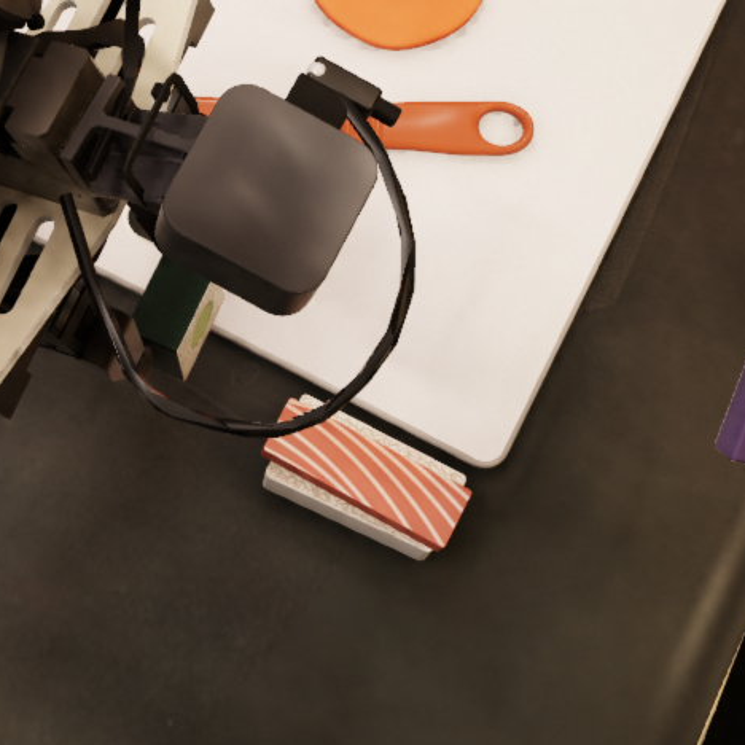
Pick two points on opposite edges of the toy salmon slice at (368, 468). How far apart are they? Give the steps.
Real size ~ 2.6 cm
Edge pixels: (350, 504), (381, 444)
Size in pixels = sqrt((381 - 350)**2 + (504 - 444)**2) = 68 px
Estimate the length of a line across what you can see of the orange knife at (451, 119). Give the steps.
Real size ~ 2.3 cm
Edge pixels: (451, 101), (451, 154)
Size in pixels = 154 - 101 = 53 px
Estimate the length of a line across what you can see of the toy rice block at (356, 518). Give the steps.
Real size ~ 6.9 cm
Edge pixels: (264, 472), (427, 554)
Size in pixels = sqrt((427 - 264)**2 + (554 - 472)**2) = 182 px
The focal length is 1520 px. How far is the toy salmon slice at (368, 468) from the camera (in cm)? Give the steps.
Distance = focal length * real size / size in pixels = 1520 * 2.6 / 68 = 58.1 cm
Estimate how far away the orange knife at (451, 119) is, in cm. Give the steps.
Distance = focal length * real size / size in pixels = 1520 * 2.3 / 53 = 66.0 cm
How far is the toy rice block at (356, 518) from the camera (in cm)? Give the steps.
Distance = focal length * real size / size in pixels = 1520 * 6.9 / 182 = 57.6 cm
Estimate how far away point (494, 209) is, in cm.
62.9
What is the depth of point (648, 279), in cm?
62.9
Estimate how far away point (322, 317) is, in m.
0.61
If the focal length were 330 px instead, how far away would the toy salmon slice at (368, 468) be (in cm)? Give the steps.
Distance = focal length * real size / size in pixels = 330 * 2.6 / 68 = 12.6 cm
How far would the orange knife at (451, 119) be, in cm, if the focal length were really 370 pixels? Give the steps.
Distance = focal length * real size / size in pixels = 370 * 2.3 / 53 = 16.1 cm
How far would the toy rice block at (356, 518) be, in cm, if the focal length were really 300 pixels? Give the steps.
Distance = focal length * real size / size in pixels = 300 * 6.9 / 182 = 11.4 cm
